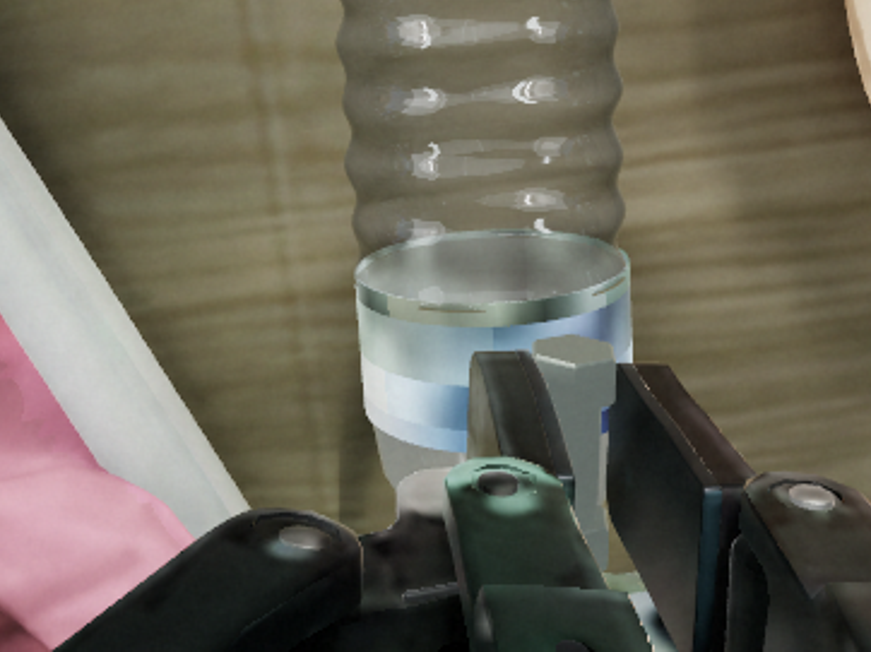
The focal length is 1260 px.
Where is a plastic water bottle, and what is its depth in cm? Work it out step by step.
Pixel: (508, 68)
Endpoints: (356, 203), (617, 182)
Span in pixels = √((617 − 356)² + (203 − 182)²) = 262 px
Real span ≈ 5.6 cm
Depth = focal length × real span / span in pixels = 1260 × 5.6 / 262 = 26.9 cm
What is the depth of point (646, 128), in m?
0.314
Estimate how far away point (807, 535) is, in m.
0.115
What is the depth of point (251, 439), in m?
0.335
